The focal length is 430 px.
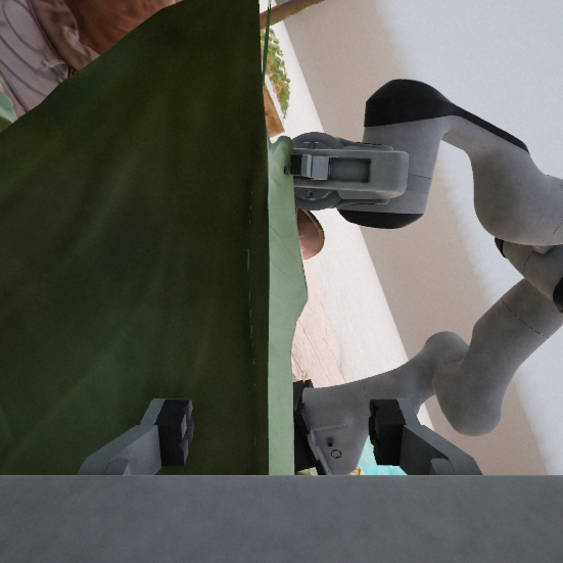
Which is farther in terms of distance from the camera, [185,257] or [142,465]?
[185,257]

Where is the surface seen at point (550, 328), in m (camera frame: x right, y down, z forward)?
(0.494, 0.084, 0.788)

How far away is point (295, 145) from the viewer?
47.1 cm

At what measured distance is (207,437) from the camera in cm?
20.6

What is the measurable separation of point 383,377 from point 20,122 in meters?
0.898

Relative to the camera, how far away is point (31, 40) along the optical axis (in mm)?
782

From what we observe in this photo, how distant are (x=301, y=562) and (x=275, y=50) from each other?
72.58 inches

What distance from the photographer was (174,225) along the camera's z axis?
0.170 metres

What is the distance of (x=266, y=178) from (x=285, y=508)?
109 millimetres

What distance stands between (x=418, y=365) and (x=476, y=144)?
21.02 inches

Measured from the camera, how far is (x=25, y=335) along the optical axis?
0.188 m

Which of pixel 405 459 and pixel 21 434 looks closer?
pixel 405 459

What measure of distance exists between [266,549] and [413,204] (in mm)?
466

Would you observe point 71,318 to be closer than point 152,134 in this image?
No

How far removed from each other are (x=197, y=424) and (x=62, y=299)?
0.082 metres

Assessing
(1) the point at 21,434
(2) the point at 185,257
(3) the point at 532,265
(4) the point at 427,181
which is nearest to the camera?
(2) the point at 185,257

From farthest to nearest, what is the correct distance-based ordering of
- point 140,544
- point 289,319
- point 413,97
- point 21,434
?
point 413,97 > point 289,319 > point 21,434 > point 140,544

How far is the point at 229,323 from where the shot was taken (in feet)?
0.612

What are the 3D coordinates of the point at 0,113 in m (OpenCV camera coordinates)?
(-0.371, -0.223, 0.552)

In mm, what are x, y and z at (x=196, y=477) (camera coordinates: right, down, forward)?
(-23, 53, 121)

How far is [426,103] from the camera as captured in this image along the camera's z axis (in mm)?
476

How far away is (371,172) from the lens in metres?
0.385

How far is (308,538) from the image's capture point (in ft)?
0.337
